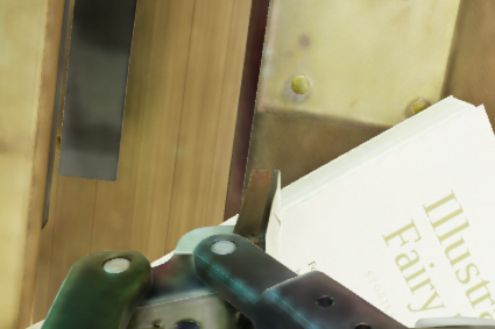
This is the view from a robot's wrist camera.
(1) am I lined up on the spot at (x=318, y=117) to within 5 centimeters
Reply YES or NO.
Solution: YES
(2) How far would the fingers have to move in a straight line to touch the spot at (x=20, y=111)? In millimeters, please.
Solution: Estimated at 149 millimeters.
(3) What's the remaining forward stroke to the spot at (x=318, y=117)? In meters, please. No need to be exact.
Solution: 0.05 meters.
